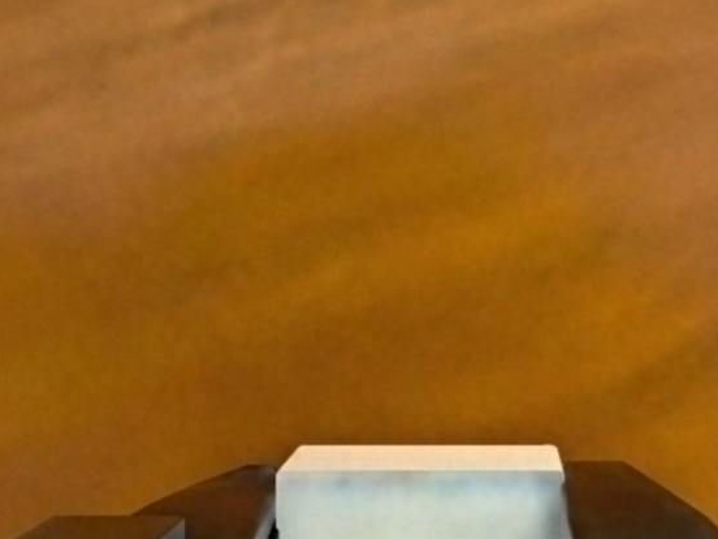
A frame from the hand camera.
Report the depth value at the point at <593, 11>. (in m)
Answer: 0.174 m
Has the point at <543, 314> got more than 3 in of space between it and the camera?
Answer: yes
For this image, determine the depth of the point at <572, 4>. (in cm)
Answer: 17.4 cm
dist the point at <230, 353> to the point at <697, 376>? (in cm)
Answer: 6.3 cm
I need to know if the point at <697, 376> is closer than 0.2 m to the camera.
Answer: yes
